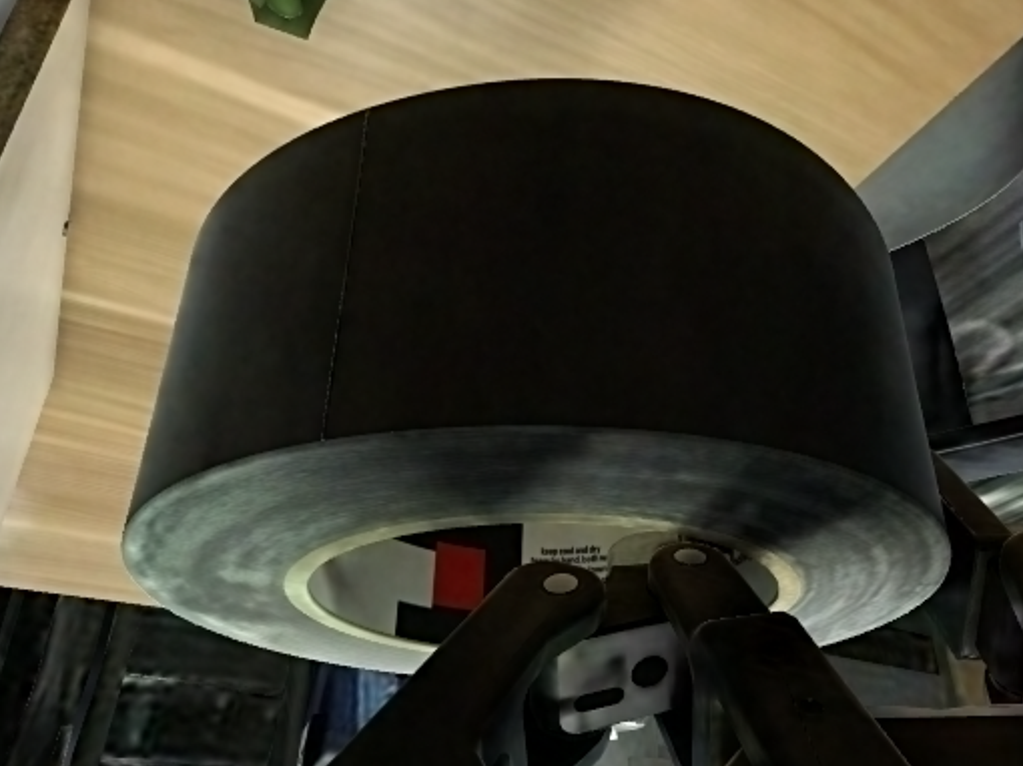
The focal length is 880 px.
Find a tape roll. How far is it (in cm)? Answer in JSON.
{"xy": [715, 285], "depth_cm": 10.2}
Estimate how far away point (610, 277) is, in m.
0.099
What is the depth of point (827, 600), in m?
0.147
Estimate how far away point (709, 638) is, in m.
0.099
